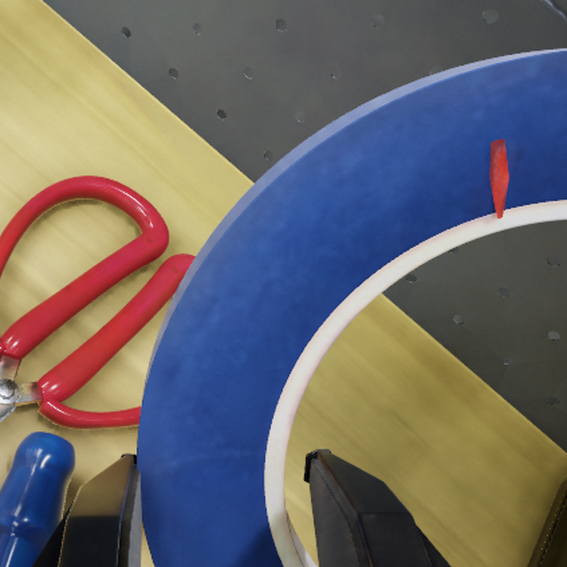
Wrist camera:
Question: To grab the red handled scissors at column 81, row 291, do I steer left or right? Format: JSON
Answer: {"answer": "left"}

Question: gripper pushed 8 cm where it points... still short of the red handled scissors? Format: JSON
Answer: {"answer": true}

